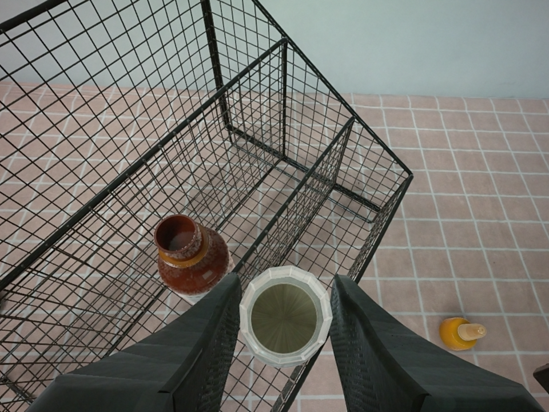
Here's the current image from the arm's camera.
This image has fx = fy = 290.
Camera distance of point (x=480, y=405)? approx. 0.044 meters
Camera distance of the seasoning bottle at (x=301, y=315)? approx. 0.128 meters
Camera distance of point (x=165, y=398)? approx. 0.046 meters
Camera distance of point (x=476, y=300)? approx. 0.330 meters
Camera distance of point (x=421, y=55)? approx. 0.417 meters
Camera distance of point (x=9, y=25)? approx. 0.160 meters
